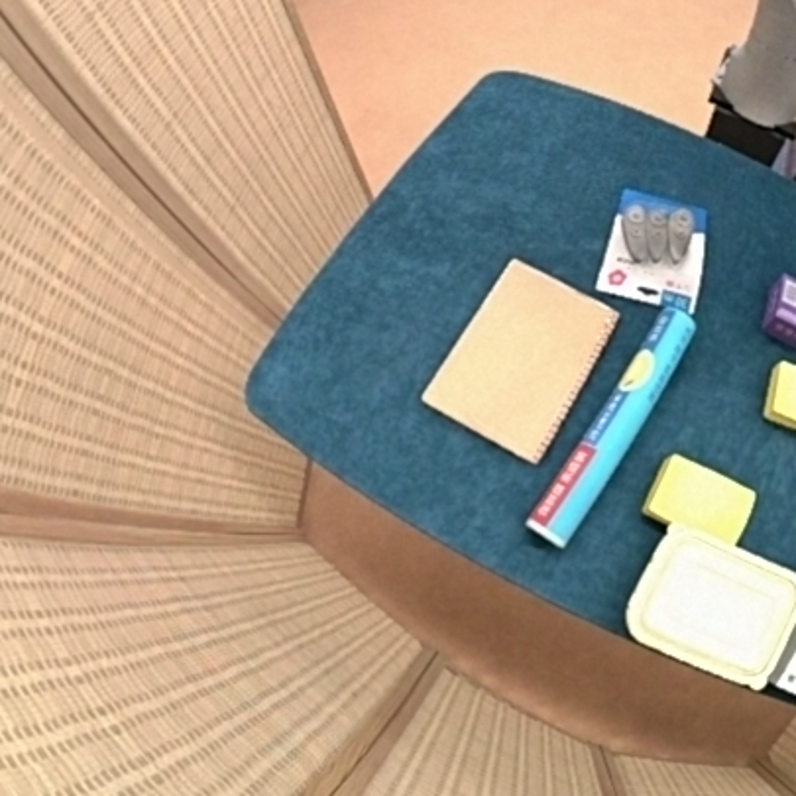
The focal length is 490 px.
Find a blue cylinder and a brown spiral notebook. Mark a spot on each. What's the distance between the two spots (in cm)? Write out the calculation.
Blue cylinder: at (594, 466), depth ≈ 47.3 cm
Brown spiral notebook: at (523, 350), depth ≈ 56.2 cm
Gap in the image plane ≈ 13.4 cm
Depth gap = 56.2 − 47.3 = 8.9 cm
Total distance = √(gap in the image plane² + depth gap²) = √(13.4² + 8.9²) = 16.1 cm
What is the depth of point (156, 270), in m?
0.655
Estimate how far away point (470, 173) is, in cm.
68.1
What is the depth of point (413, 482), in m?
0.530
